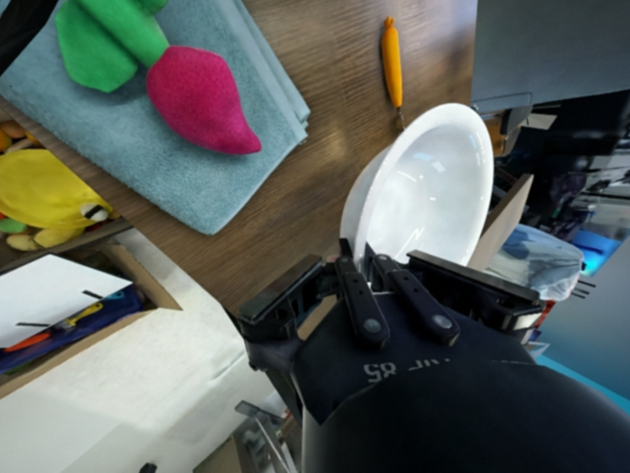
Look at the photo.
Which is closer to where the photo was taken from, the orange handled fork @ column 392, row 50 or the spot at pixel column 131, row 103?
The spot at pixel column 131, row 103
Check which of the spot at pixel column 130, row 318 and the spot at pixel column 332, row 379 is farther from the camera.
The spot at pixel column 130, row 318
Which of the spot at pixel column 229, row 12 and the spot at pixel column 502, row 63 is the camera farther from?
The spot at pixel column 502, row 63
